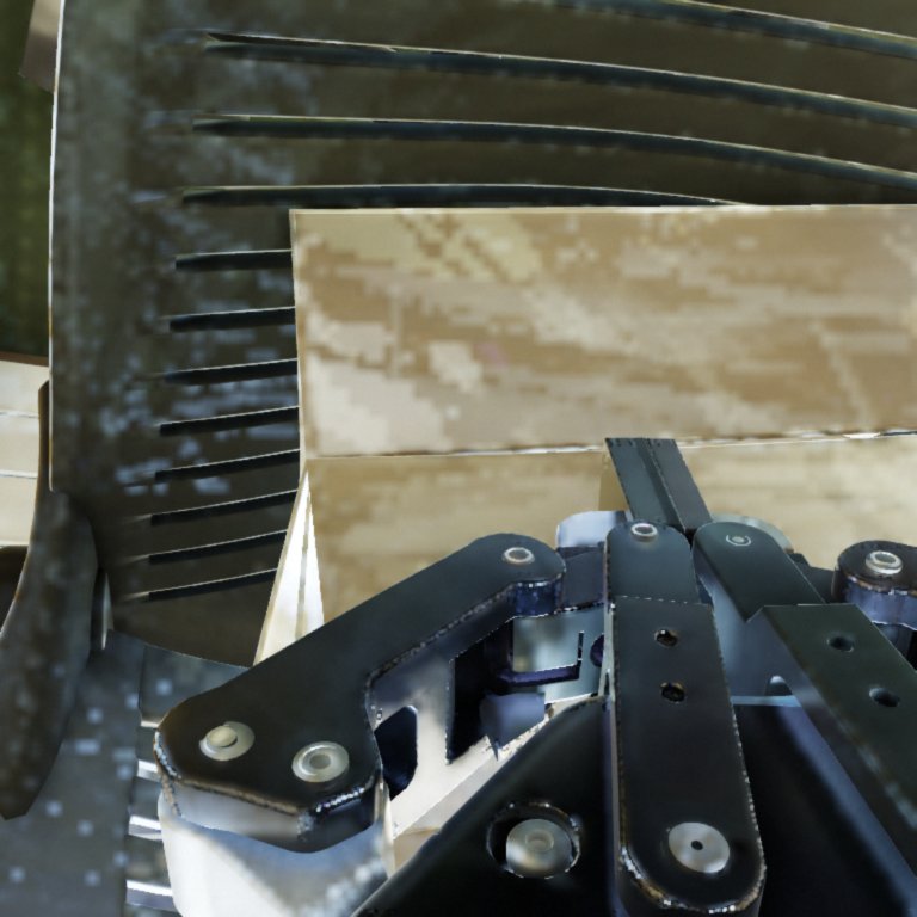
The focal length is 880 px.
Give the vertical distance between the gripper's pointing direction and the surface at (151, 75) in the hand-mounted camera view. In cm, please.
Up: 7.1 cm.
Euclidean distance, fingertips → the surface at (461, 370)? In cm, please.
9.8 cm.
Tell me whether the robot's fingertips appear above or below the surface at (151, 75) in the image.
Below.
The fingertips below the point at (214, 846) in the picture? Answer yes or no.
No.
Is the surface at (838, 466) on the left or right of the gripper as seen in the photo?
Right.
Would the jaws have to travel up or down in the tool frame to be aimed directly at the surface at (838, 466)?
Down.
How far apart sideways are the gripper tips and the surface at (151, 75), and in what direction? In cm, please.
Left: 13.2 cm.
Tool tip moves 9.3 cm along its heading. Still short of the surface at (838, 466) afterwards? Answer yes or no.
No.
